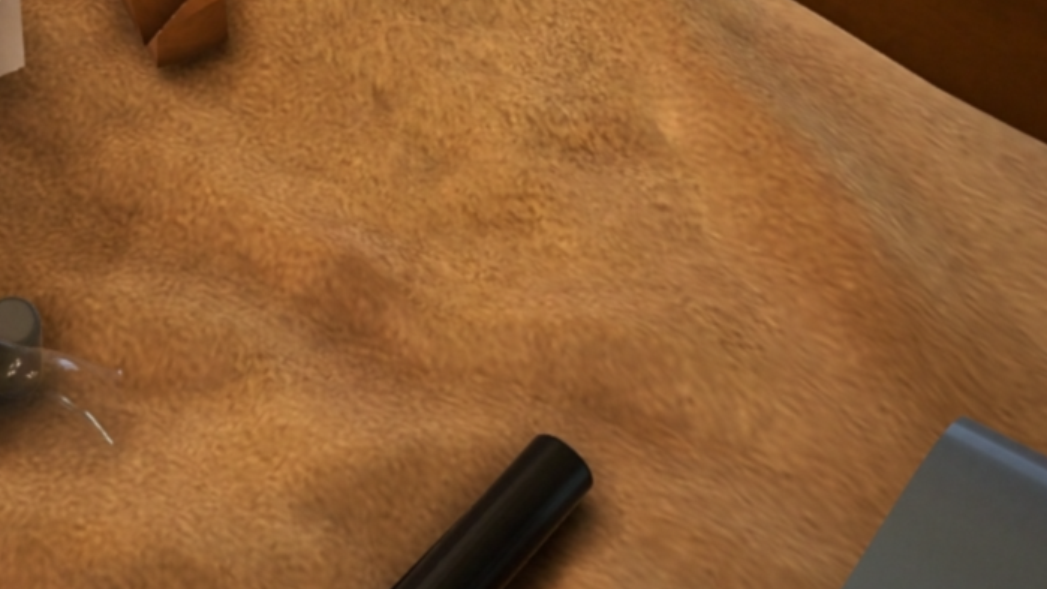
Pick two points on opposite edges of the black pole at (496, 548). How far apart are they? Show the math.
True size ≈ 1.7 cm
Edge pixels: (461, 515), (519, 570)
Size in pixels = √((519 − 461)² + (570 − 515)²) = 80 px
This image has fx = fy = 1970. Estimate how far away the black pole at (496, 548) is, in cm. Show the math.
Depth = focal length × true size / size in pixels = 1970 × 1.7 / 80 = 41.9 cm
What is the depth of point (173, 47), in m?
0.52
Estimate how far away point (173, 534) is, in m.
0.43
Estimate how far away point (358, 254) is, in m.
0.48
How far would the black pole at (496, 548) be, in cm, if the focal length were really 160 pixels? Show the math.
Depth = focal length × true size / size in pixels = 160 × 1.7 / 80 = 3.4 cm
